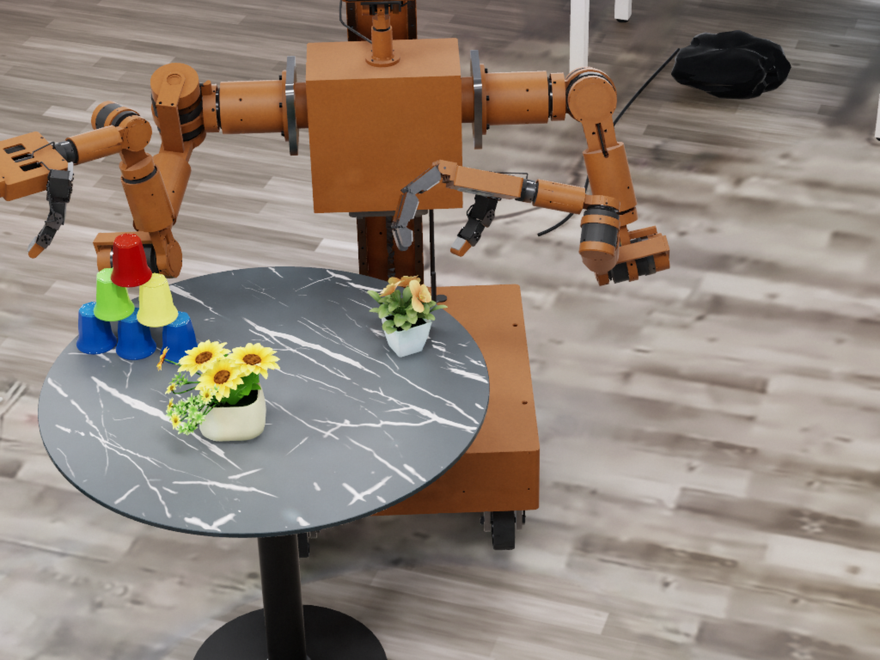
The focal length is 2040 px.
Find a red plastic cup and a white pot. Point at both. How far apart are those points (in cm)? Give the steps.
Red plastic cup: pixel (123, 263), depth: about 365.1 cm
White pot: pixel (412, 328), depth: about 370.0 cm
Difference across the image: about 53.0 cm
Depth difference = 370.0 - 365.1 = 4.9 cm
Distance = sqrt(difference across the image^2 + depth difference^2) = sqrt(53.0^2 + 4.9^2) = 53.2 cm
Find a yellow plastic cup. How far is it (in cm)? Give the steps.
Location: (154, 309)
Opposite edges: (146, 282), (161, 326)
Span in pixels = sqrt((161 - 146)^2 + (326 - 282)^2) = 46 px
Real span: about 8.5 cm
Distance from the camera = focal length * real span / span in pixels = 2040 * 8.5 / 46 = 377.0 cm
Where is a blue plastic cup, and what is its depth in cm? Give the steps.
Location: (95, 330)
Opposite edges: (78, 328), (111, 328)
Span in pixels = 111 - 78 = 33 px
Real span: about 6.0 cm
Distance from the camera = focal length * real span / span in pixels = 2040 * 6.0 / 33 = 370.9 cm
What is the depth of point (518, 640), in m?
4.15
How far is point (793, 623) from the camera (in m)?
4.17
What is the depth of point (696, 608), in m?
4.21
